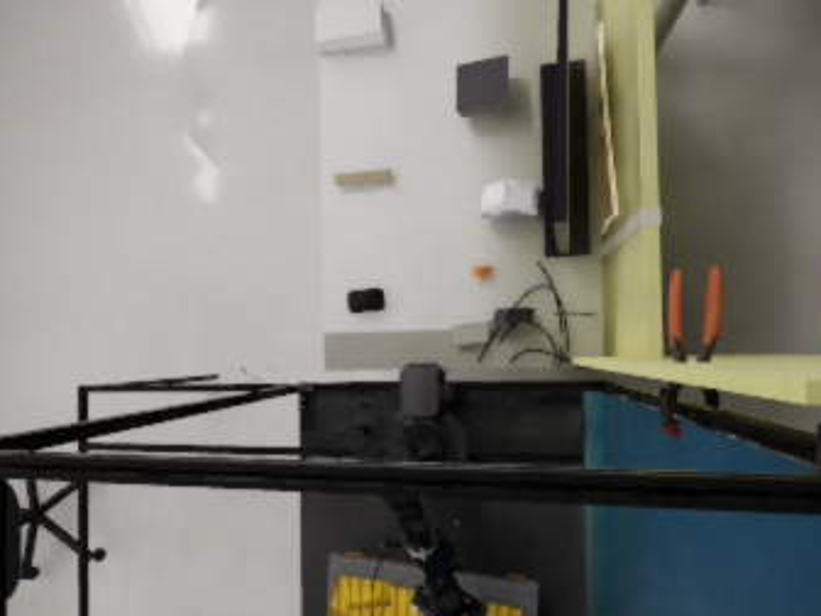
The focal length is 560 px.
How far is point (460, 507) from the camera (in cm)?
136.9
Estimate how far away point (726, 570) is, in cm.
61.0
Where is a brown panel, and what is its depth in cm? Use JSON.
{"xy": [612, 206], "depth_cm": 115.7}
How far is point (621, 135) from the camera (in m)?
1.20
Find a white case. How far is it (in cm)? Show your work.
Position in the image: (348, 20)
Endpoints: (315, 32), (385, 19)
Apparent size = √((385 − 315)² + (32 − 19)²) = 71 px
Actual size ≈ 18.0 cm
Depth = focal length × actual size ÷ apparent size = 560 × 18.0 ÷ 71 = 142.0 cm
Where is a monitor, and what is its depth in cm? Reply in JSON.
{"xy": [560, 143], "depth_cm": 100.9}
